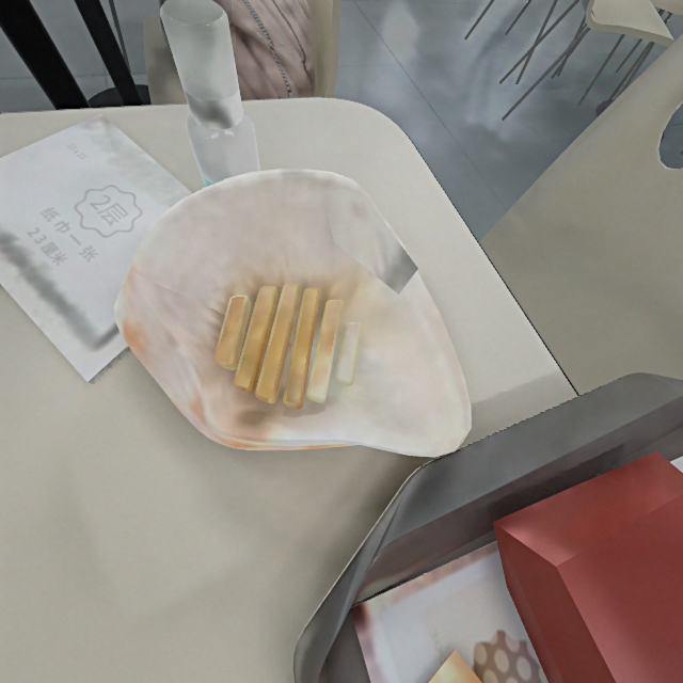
the depth at the fry near (344, 362) (centimeters)? Just the number.
13.4
How much is the distance from the fry near (344, 362) to the printed tray liner near (464, 604) (centimeters)? Just the number.
12.3
If I'm looking through this camera, how far away is the printed tray liner near (464, 604) (centimeters)? Just the number.
13.3
Please report the distance between the lens and the small container near (229, 126). Measure in centimeters. Just the number.
15.1
does the camera sit more than 7 cm from the spot at pixel (107, 273)
yes
How much is the distance from the spot at pixel (107, 273) to the spot at pixel (106, 317) (centimeters)? Just the number.
3.1
quick check: the spot at pixel (106, 317) or the spot at pixel (187, 399) closer to cam?
spot at pixel (187, 399)
